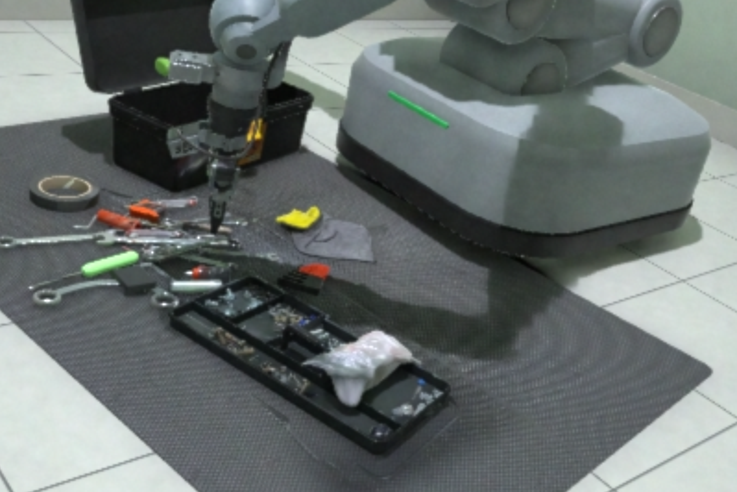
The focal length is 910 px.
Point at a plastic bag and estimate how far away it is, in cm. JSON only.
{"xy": [357, 367], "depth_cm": 110.9}
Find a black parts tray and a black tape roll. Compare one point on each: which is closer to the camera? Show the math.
Black parts tray: pixel (401, 411), depth ~ 113.1 cm
Black tape roll: pixel (60, 204), depth ~ 142.6 cm
Comparison: 113.1 < 142.6
Closer: black parts tray
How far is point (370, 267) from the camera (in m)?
1.469
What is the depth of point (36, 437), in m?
0.985
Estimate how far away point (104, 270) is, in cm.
129.4
